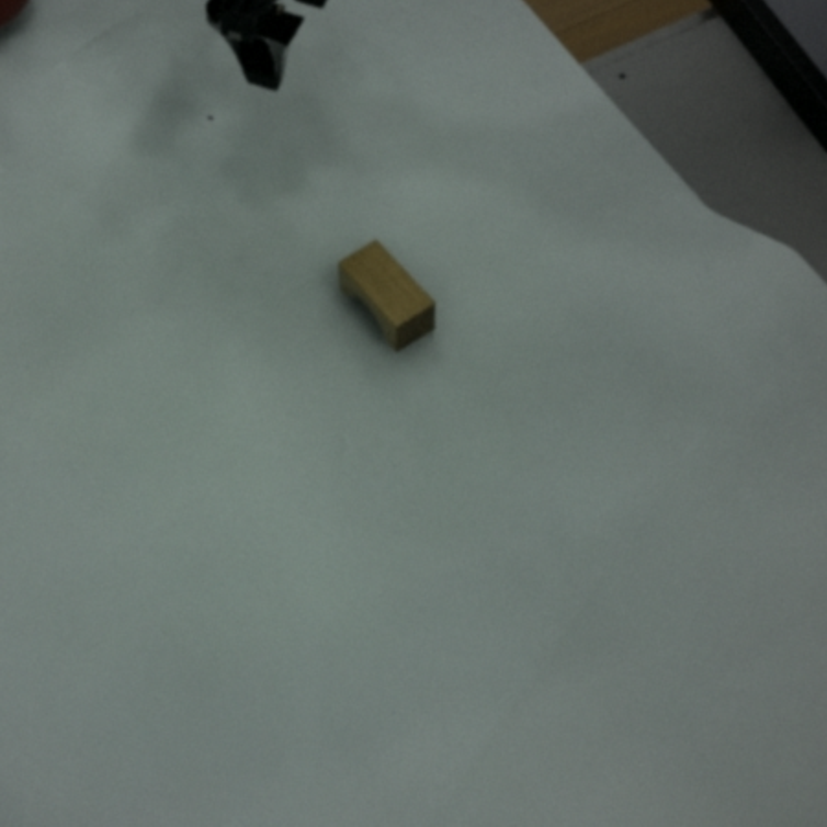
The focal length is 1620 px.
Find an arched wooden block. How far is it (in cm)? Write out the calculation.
Position in the image: (381, 289)
Edge pixels: (351, 255), (423, 336)
Apparent size = sqrt((423 - 351)^2 + (336 - 255)^2) = 108 px
True size: about 6.4 cm
Depth = focal length * true size / apparent size = 1620 * 6.4 / 108 = 96.0 cm
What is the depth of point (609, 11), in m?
2.156
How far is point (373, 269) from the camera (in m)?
0.956
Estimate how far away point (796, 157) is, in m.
1.494
